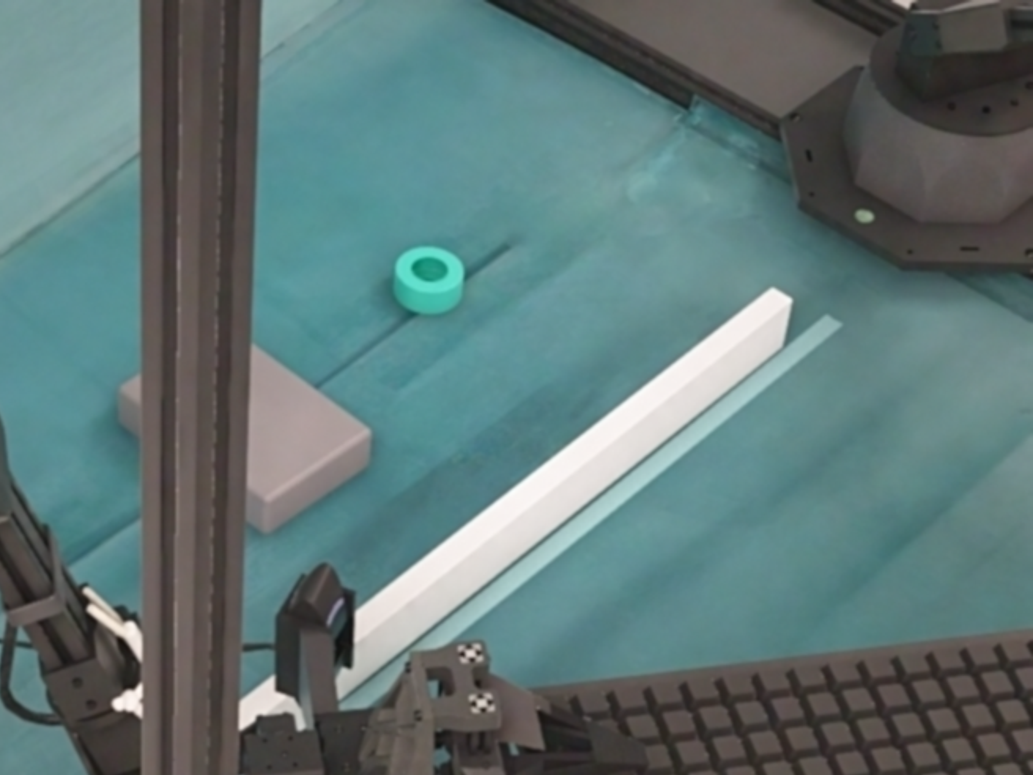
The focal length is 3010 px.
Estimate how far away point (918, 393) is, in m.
1.89
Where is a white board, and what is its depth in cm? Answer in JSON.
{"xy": [679, 402], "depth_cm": 182.4}
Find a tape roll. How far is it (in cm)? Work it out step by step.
Position in the image: (422, 265)
Endpoints: (395, 280), (462, 280)
Span in the image = 462 - 395 = 67 px
Physical span ≈ 4.2 cm
Distance = focal length × physical span / span in the image = 3010 × 4.2 / 67 = 188.7 cm
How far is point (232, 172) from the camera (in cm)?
70.6
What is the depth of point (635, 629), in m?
1.73
